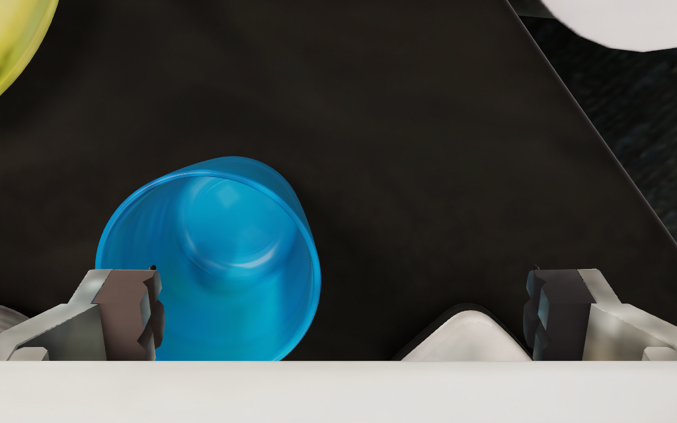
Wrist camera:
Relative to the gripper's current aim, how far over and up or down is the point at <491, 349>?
6.5 cm to the right, 10.0 cm down.
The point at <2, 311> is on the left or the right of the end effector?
Left.
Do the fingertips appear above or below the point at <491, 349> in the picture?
Above.
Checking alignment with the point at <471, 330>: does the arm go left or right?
Right.
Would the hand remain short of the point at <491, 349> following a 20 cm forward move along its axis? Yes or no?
No.
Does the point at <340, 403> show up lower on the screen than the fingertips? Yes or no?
Yes.
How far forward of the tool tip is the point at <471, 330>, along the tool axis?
12.8 cm.
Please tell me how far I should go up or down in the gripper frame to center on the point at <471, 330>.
9.2 cm down.
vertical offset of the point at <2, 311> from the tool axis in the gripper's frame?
7.9 cm down.
